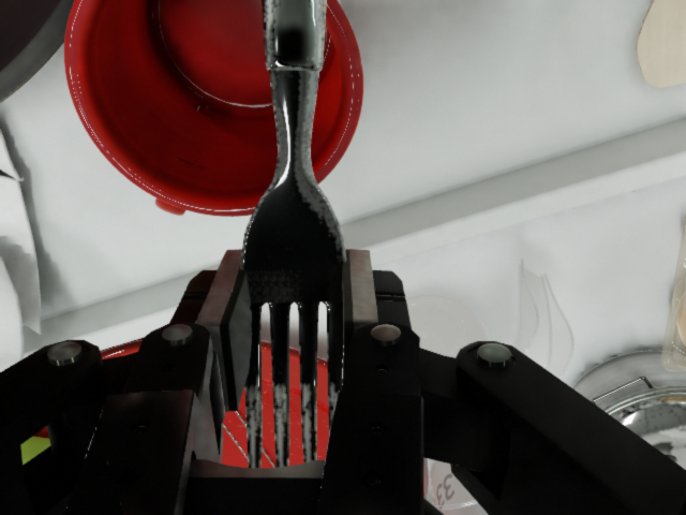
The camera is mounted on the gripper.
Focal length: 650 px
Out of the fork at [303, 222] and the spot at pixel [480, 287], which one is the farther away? The spot at pixel [480, 287].
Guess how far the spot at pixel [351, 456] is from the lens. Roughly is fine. Approx. 8 cm.
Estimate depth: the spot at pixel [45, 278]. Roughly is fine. Approx. 34 cm.
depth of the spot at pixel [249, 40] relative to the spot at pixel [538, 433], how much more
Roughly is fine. Approx. 18 cm.
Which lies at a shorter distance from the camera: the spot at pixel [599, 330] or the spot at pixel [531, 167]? The spot at pixel [531, 167].
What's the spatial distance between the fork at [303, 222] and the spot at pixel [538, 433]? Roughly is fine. Approx. 7 cm.
